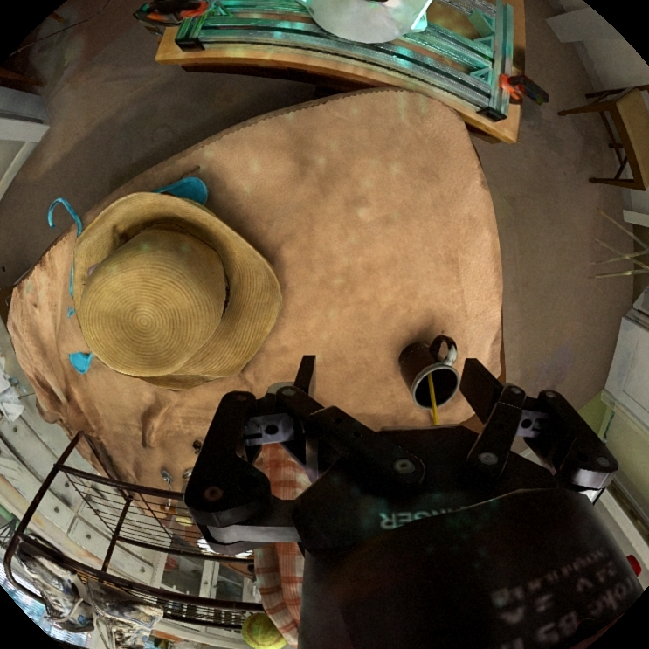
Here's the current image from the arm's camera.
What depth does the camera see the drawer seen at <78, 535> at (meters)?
0.857
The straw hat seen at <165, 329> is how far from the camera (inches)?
11.0
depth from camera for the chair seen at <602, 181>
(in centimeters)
92.6
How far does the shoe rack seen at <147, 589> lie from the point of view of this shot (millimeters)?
201
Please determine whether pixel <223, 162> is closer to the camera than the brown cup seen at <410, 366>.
Yes.
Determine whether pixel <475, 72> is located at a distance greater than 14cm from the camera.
Yes.
